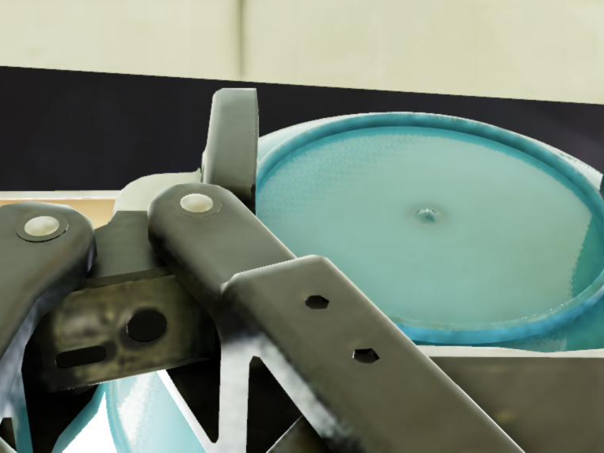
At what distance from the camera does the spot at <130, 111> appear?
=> Approximately 264mm
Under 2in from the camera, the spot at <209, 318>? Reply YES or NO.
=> NO
